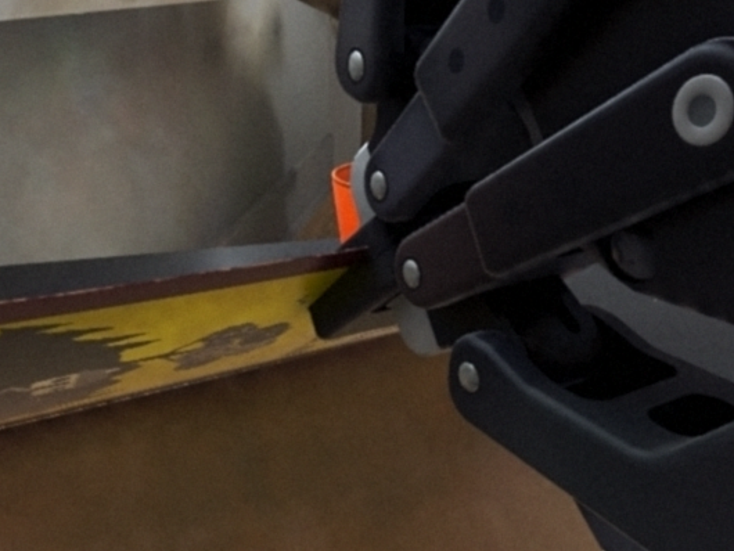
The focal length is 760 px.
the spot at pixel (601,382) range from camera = 4.7 in.
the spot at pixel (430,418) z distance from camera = 9.4 in.
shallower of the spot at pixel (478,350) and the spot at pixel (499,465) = The spot at pixel (478,350).
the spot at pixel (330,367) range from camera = 9.3 in.
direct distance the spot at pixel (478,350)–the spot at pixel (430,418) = 5.4 in.
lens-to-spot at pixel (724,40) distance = 2.7 in.
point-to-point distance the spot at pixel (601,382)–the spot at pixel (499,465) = 5.0 in.
